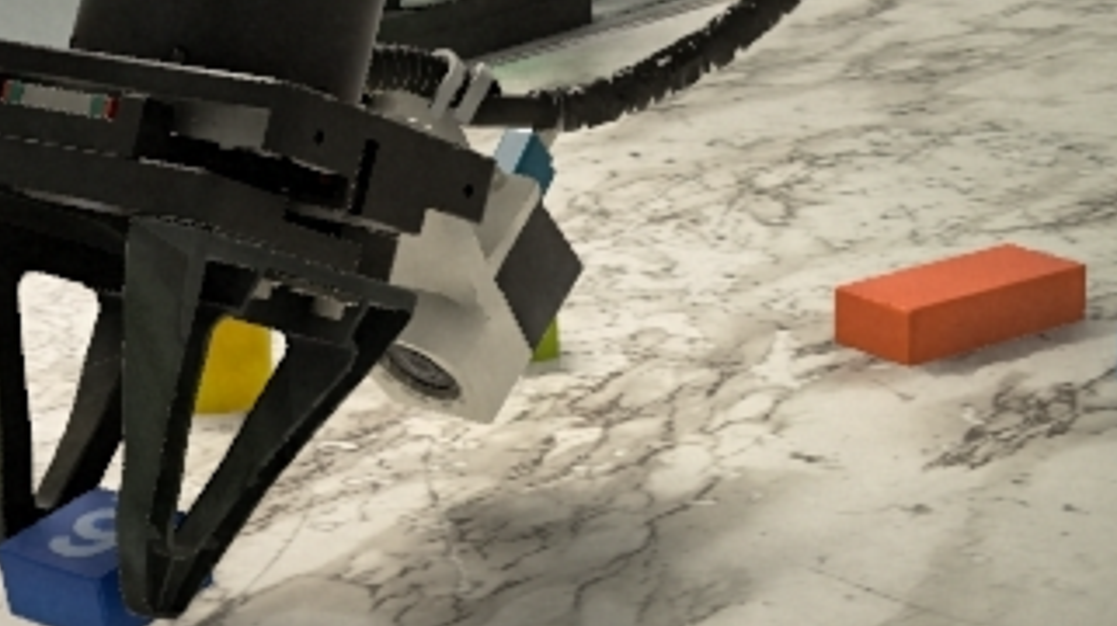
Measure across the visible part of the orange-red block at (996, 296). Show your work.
Physical size ≈ 6.6 cm
Endpoints: (835, 336), (1085, 274)
Size in pixels = √((1085 − 835)² + (336 − 274)²) = 258 px
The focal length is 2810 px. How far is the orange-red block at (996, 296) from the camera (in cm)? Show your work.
Depth = focal length × physical size / size in pixels = 2810 × 6.6 / 258 = 71.9 cm
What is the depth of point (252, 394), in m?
0.697
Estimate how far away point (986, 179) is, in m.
0.868
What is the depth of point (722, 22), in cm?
59.2
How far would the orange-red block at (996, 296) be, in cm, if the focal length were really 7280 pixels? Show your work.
Depth = focal length × physical size / size in pixels = 7280 × 6.6 / 258 = 186.2 cm
